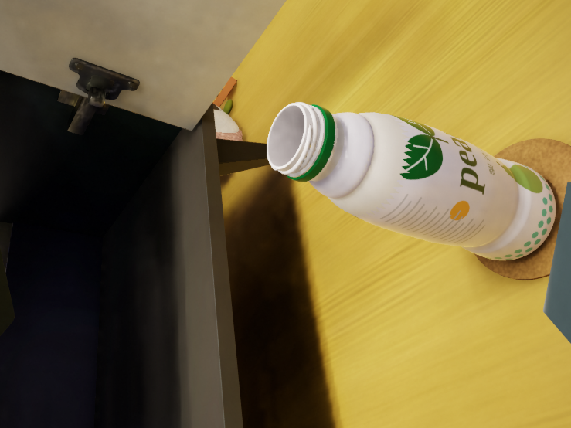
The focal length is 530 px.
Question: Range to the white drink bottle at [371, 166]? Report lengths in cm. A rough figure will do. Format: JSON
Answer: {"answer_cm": 27}

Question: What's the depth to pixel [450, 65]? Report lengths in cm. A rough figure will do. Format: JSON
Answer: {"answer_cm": 46}

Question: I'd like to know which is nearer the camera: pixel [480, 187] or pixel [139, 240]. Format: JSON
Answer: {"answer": "pixel [480, 187]"}

